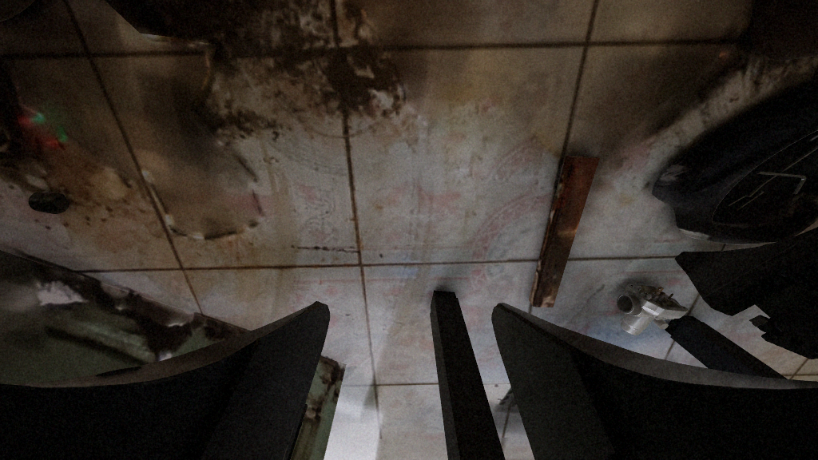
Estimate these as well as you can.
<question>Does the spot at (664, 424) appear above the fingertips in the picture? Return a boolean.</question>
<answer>False.</answer>
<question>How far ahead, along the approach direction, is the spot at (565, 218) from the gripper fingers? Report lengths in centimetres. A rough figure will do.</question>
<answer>The spot at (565, 218): 23 cm.</answer>
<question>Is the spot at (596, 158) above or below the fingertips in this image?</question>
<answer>The spot at (596, 158) appears above the fingertips in the image.</answer>
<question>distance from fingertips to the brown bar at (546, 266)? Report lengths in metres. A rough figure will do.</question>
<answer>0.36 m in a straight line.</answer>
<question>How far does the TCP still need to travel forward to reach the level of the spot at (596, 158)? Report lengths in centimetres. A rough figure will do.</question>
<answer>25 cm in the pointing direction.</answer>
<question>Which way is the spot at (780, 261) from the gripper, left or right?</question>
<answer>I'm going with right.</answer>
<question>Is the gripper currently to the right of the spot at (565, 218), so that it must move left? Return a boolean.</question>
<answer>False</answer>
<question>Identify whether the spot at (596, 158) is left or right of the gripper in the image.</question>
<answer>My answer: right.</answer>
